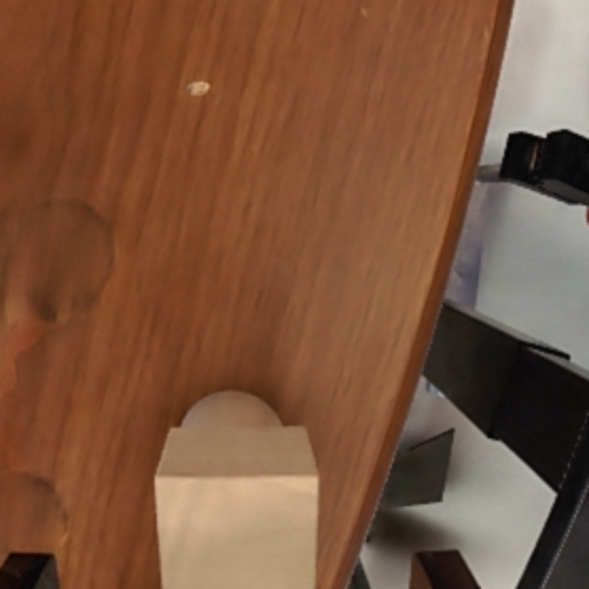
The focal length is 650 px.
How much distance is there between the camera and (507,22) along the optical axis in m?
0.166

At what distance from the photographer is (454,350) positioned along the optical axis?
1.938 ft

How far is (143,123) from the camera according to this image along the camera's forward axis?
0.522 feet

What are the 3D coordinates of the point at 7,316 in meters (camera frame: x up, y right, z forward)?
(-0.005, -0.078, 0.163)

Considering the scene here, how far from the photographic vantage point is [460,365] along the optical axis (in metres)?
0.565

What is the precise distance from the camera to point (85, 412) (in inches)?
6.61

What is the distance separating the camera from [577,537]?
213mm

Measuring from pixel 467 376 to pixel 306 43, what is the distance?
43.3cm

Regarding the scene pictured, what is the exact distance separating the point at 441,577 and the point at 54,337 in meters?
0.120

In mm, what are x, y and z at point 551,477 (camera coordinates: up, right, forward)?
(-111, 162, 370)

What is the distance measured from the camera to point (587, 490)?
0.691 ft

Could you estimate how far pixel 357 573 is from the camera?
15.57 inches

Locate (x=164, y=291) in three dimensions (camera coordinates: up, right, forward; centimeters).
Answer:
(0.1, -3.4, 16.5)

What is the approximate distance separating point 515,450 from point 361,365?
0.995ft

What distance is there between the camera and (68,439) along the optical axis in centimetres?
16.8
